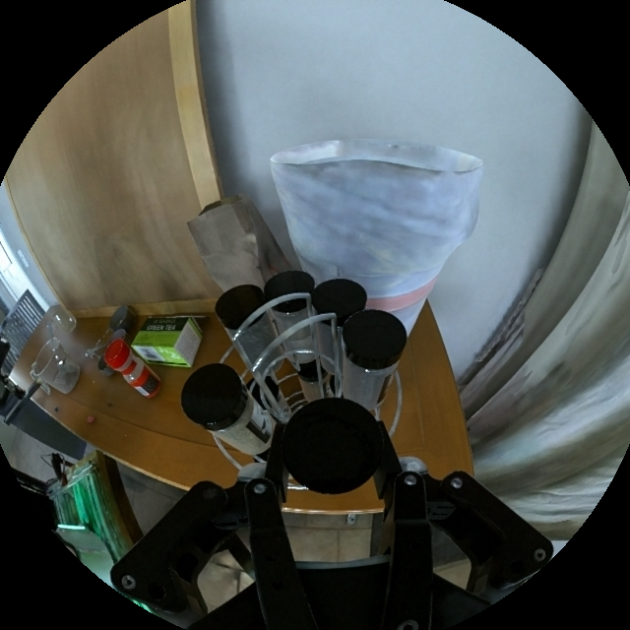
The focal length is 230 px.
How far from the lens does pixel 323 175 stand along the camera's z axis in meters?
0.151

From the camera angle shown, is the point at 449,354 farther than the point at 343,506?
Yes

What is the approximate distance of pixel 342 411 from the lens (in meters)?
0.097

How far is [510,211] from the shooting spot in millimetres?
415

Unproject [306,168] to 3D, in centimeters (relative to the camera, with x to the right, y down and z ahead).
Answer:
(-0.6, -11.1, 15.4)

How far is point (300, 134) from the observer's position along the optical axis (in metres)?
0.361

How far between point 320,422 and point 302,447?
13 mm

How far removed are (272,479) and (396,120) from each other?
53.4cm

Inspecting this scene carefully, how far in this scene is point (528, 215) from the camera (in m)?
0.407

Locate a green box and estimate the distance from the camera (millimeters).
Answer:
[161, 335], 399 millimeters

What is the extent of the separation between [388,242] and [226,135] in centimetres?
42.9

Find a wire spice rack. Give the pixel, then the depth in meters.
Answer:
(246, 324), 0.138 meters

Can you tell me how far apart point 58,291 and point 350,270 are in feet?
3.485

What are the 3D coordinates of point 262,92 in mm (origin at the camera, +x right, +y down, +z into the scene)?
(-99, -420, 291)

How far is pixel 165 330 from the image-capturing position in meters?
0.408

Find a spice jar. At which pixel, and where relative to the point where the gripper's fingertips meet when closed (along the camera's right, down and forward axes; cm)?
(246, 421), offset (-5.3, 0.7, 2.6)

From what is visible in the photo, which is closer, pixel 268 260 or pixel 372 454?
pixel 372 454

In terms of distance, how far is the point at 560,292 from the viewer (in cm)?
38.9

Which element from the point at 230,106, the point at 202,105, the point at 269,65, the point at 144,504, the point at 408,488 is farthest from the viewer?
the point at 144,504

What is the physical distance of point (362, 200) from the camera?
0.501 feet
